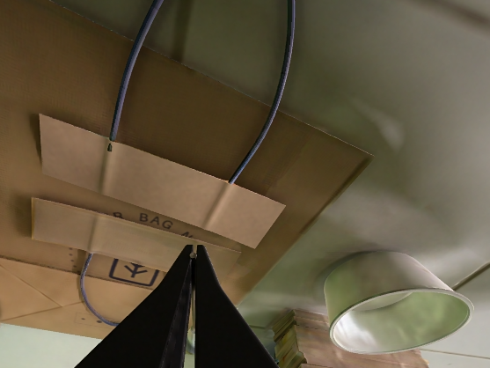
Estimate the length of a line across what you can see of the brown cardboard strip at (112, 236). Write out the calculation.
Real size ≈ 15.7 cm
Opposite edges: (31, 217), (232, 266)
Size in the image = sqrt((232 - 31)^2 + (266 - 217)^2) = 207 px
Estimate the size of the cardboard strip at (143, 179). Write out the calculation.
Real size ≈ 15.9 cm
Opposite edges: (40, 143), (272, 225)
Size in the image = sqrt((272 - 40)^2 + (225 - 143)^2) = 246 px
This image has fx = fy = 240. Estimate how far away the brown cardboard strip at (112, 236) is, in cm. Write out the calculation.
Depth = focal length * real size / size in the image = 240 * 15.7 / 207 = 18.2 cm
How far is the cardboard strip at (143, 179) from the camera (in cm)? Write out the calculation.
Depth = focal length * real size / size in the image = 240 * 15.9 / 246 = 15.5 cm
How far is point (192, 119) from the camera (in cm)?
13.8
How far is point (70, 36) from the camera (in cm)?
11.4
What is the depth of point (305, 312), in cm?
26.3
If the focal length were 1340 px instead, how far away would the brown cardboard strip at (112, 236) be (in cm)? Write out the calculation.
Depth = focal length * real size / size in the image = 1340 * 15.7 / 207 = 101.6 cm
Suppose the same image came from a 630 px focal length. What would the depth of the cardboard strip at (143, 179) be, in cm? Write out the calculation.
Depth = focal length * real size / size in the image = 630 * 15.9 / 246 = 40.7 cm
